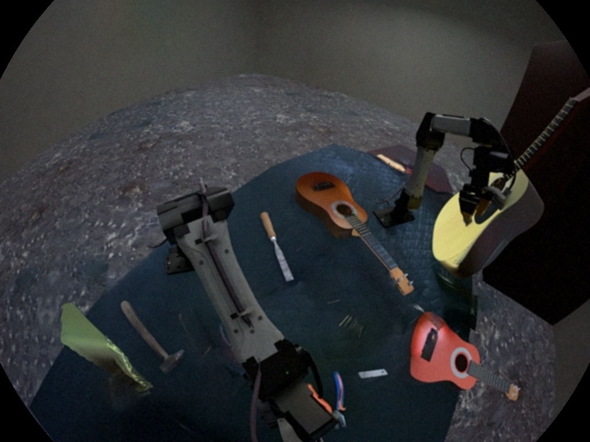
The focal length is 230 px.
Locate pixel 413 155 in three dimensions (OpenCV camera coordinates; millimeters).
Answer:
(848, -466, 1408)

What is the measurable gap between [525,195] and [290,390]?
77.2 centimetres

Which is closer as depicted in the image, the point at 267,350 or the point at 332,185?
the point at 267,350

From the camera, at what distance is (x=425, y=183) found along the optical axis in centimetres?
115.5

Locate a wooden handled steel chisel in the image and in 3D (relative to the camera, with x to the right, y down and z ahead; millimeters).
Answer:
(265, 219), at (-100, -5, 774)

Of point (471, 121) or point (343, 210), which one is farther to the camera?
point (343, 210)

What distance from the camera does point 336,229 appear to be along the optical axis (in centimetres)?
77.5

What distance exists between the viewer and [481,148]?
438 millimetres

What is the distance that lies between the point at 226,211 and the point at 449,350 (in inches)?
27.11

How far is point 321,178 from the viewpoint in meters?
0.937

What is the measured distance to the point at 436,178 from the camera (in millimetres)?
1236

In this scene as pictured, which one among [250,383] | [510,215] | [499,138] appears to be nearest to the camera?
[250,383]

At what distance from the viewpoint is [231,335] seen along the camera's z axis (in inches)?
8.82

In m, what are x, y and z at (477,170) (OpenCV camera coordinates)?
(0.494, -0.137, 0.460)

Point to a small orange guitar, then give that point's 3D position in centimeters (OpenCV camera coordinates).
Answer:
(340, 220), at (16.0, -0.1, 77.5)

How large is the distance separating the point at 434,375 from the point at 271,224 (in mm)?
696

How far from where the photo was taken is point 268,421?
28.5 centimetres

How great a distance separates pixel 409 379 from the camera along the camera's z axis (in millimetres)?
437

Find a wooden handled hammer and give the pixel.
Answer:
(150,340)

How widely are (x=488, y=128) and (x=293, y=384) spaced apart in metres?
0.707
